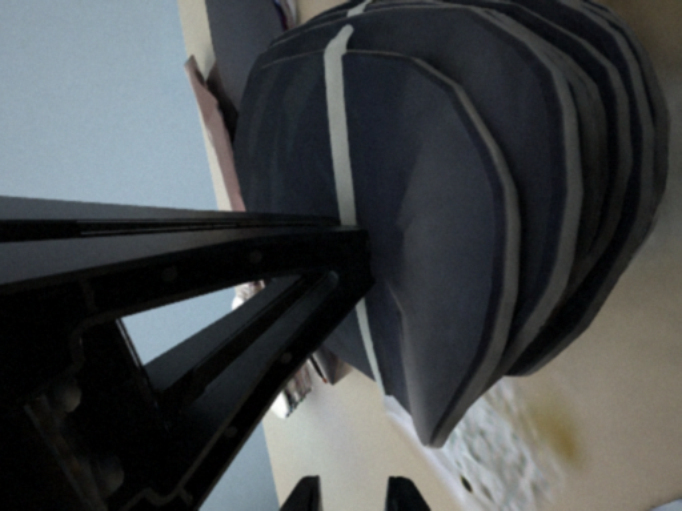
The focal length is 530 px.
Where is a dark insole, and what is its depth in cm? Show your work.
Pixel: (432, 244)
Edge pixels: (421, 60), (459, 421)
Size in pixels = sqrt((459 - 421)**2 + (421 - 60)**2) = 363 px
Real size ~ 5.9 cm
Distance = focal length * real size / size in pixels = 530 * 5.9 / 363 = 8.6 cm
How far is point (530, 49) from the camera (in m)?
0.061
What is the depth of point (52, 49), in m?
1.172
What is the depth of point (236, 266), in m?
0.110
